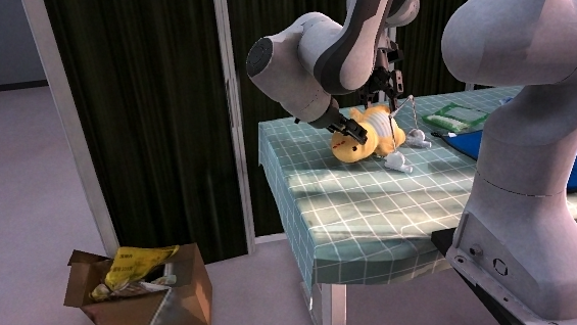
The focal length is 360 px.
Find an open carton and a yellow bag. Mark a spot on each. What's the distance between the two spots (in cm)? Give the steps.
Open carton: pixel (144, 315), depth ≈ 122.3 cm
Yellow bag: pixel (127, 259), depth ≈ 130.9 cm
Gap across the image ≈ 18.4 cm
Depth gap = 130.9 - 122.3 = 8.6 cm
Distance = √(gap across the image² + depth gap²) = √(18.4² + 8.6²) = 20.3 cm
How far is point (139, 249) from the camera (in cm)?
133.6
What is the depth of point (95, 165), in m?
1.271
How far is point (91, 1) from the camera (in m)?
1.088
